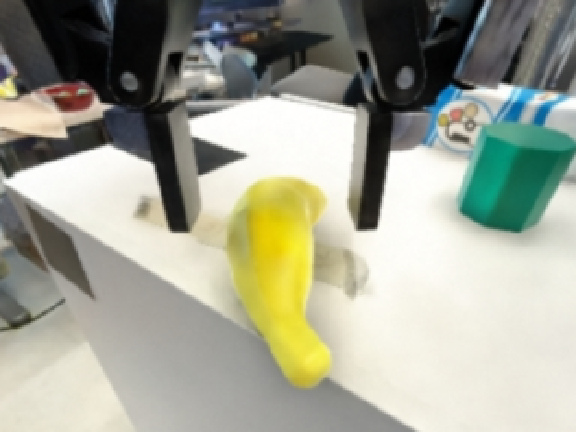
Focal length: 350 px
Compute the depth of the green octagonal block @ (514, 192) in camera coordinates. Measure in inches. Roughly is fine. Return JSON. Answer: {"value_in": 6}
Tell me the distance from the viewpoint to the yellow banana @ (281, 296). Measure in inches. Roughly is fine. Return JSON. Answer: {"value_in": 4}
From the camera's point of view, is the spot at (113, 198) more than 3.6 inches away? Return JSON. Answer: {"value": true}
